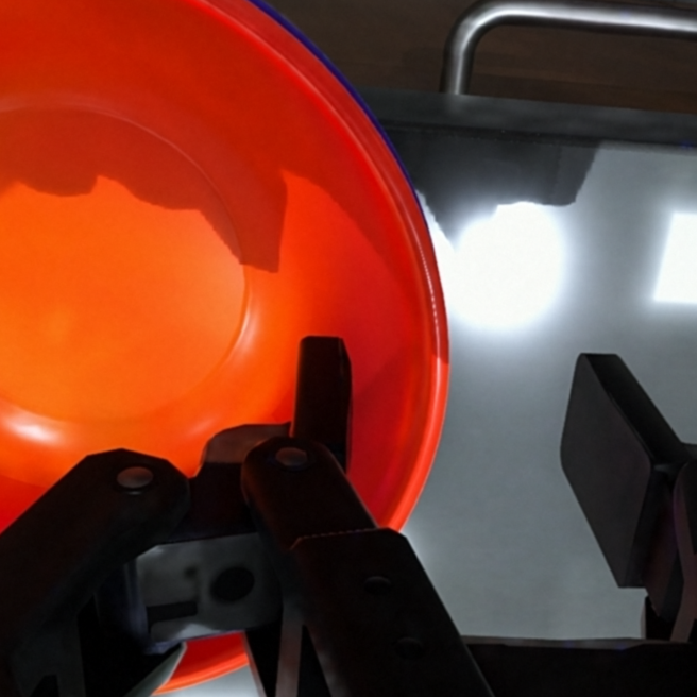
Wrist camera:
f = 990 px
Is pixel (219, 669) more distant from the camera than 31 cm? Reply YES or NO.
NO
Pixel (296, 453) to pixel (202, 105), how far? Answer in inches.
3.5 in
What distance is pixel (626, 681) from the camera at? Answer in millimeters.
93 mm
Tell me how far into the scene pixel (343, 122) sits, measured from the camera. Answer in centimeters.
14.8 cm
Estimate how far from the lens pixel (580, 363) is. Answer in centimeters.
16.4 cm
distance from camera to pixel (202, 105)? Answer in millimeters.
185 mm
